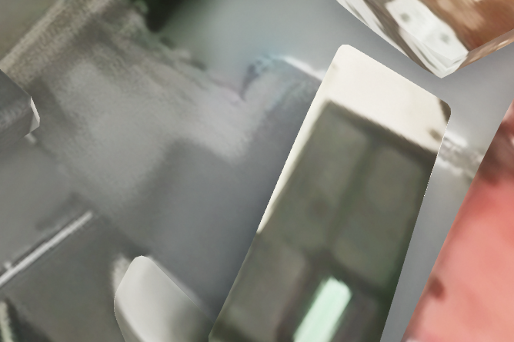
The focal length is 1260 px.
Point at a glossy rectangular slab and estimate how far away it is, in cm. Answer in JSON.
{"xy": [365, 118], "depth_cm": 42.2}
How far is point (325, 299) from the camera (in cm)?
40.6
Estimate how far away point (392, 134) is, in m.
0.421
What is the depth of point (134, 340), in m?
0.425
